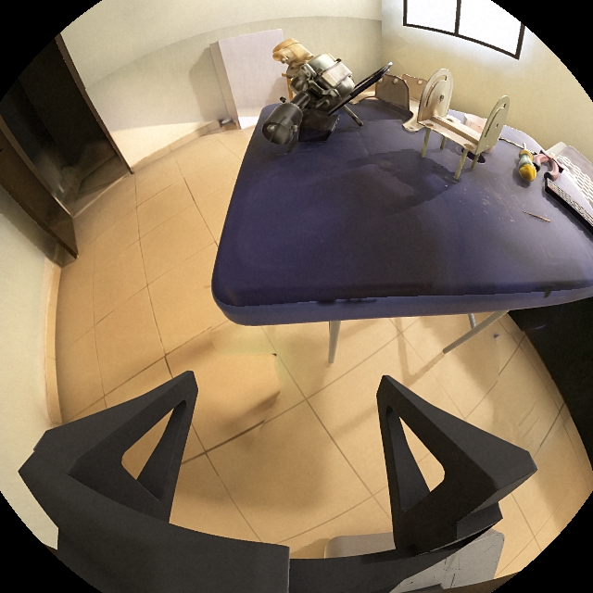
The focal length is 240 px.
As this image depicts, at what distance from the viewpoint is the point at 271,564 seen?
23mm

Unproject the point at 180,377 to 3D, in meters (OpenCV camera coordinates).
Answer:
(-0.051, 0.035, 0.094)

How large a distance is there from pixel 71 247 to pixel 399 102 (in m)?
1.99

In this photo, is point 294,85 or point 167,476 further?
point 294,85

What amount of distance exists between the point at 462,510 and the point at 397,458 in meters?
0.05

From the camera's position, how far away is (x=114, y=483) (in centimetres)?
4.2

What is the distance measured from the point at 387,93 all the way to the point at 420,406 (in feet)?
1.52

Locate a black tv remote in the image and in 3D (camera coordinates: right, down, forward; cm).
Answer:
(553, 193), at (37.9, -15.2, 19.1)

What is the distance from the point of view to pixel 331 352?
0.66 meters

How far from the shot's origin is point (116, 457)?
0.152 feet

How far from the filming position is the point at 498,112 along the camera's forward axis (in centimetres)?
13.4

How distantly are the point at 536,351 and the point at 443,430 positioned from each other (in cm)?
116.8

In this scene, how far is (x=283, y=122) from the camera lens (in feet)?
0.68

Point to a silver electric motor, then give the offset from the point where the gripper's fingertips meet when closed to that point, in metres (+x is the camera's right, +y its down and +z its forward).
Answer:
[326, 93], offset (0.041, -0.283, 0.110)

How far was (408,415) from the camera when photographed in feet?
0.25

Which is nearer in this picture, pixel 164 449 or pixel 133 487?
pixel 133 487

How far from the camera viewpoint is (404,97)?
0.28 meters

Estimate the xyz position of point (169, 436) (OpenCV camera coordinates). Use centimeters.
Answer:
(-5.5, 6.1, 8.4)

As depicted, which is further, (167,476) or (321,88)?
(321,88)

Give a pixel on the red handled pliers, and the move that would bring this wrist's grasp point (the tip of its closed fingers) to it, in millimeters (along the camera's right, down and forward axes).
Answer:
(536,164), offset (400, -259, 109)
